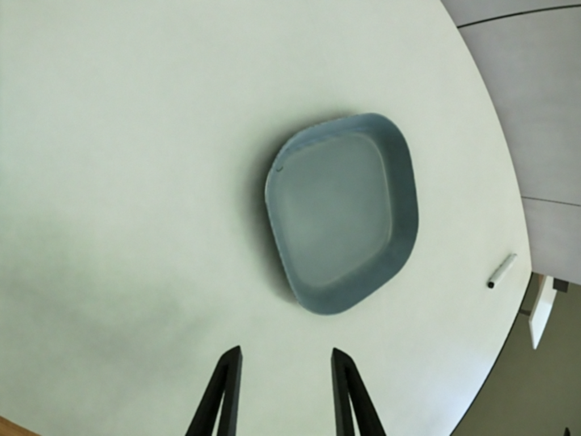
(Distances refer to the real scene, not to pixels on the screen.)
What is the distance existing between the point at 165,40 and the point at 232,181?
9.7 cm

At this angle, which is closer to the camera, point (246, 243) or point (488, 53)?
point (246, 243)

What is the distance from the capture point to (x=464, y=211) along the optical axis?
322 millimetres

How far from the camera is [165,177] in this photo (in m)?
0.15

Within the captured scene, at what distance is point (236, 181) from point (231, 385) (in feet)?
0.38

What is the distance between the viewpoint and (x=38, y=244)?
114 mm

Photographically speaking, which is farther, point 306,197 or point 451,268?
point 451,268

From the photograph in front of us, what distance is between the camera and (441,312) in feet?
1.09

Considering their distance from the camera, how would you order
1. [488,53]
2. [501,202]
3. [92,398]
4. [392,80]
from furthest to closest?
[501,202] > [488,53] > [392,80] > [92,398]

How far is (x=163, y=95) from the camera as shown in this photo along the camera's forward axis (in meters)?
0.14

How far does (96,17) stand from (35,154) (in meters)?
0.08

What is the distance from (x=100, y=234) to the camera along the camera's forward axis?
0.13 m

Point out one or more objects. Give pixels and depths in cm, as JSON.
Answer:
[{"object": "grey blue tray", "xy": [364, 187], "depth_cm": 21.8}]

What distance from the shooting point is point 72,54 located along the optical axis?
10.6 centimetres

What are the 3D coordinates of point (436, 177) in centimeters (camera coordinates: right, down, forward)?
(15.5, -4.3, 27.5)

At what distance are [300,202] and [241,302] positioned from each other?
0.08 meters

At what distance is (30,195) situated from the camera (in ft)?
0.36

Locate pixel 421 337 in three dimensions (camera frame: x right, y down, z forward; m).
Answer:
(0.168, 0.153, 0.317)
